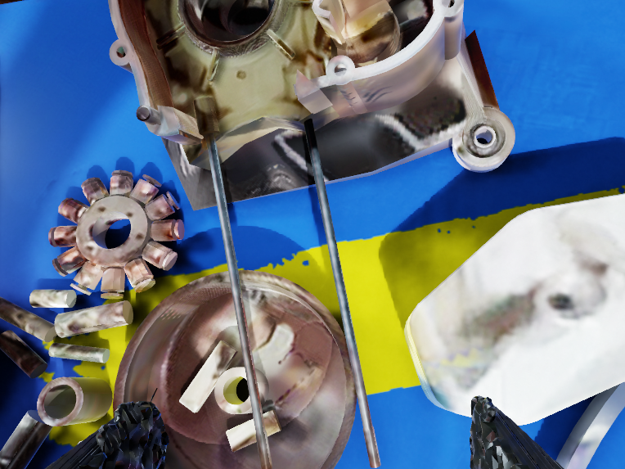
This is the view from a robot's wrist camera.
Q: Give me the depth of the metal sleeve at <91, 399>. Tell me briefly.
A: Approximately 0.318 m.
Q: Estimate how far from the lens the stator coil at <150, 227> is. Tell me briefly.
A: Roughly 0.357 m from the viewpoint.
Q: Work out which of point <550, 462> and point <336, 69> is closer to the camera. Tell me briefly.
A: Pretty sure it's point <550, 462>.
Q: Looking at this photo, is point <183, 380> or point <601, 255> farther from where the picture was taken? Tell me briefly.
A: Point <183, 380>, by depth.
Q: Report the depth value at point <333, 38>. Tell me briefly.
A: Maybe 0.285 m.
Q: What's the range from the camera to point <472, 160>? Tell me briefly.
A: About 0.335 m from the camera.
